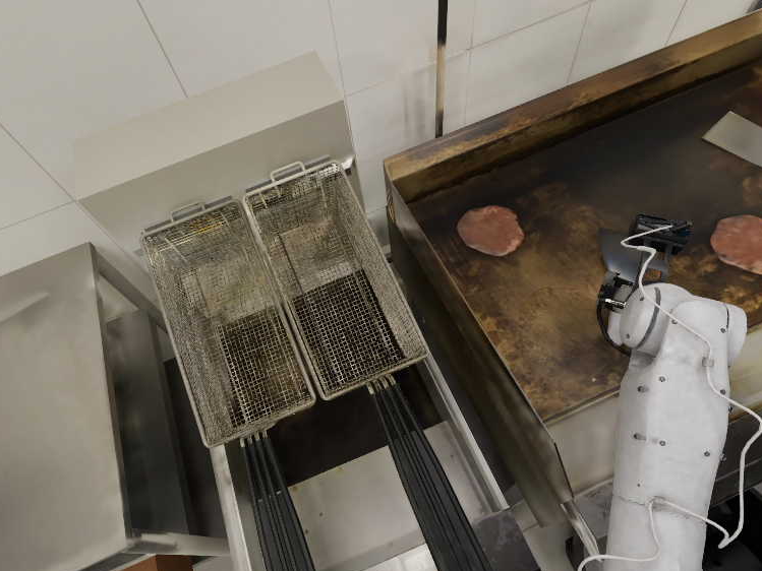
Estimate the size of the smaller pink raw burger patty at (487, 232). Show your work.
Actual span ≈ 11.7 cm
Edge pixels: (464, 242), (517, 220)
Apparent span = √((517 - 464)² + (242 - 220)²) = 57 px
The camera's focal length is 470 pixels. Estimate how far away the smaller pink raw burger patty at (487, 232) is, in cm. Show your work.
Distance = focal length · actual span / apparent span = 470 · 11.7 / 57 = 96.5 cm
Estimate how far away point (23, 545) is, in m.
0.775
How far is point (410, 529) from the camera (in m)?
0.738
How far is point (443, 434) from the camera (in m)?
0.811
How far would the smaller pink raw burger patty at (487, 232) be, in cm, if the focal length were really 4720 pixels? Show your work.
Distance = focal length · actual span / apparent span = 4720 · 11.7 / 57 = 968.8 cm
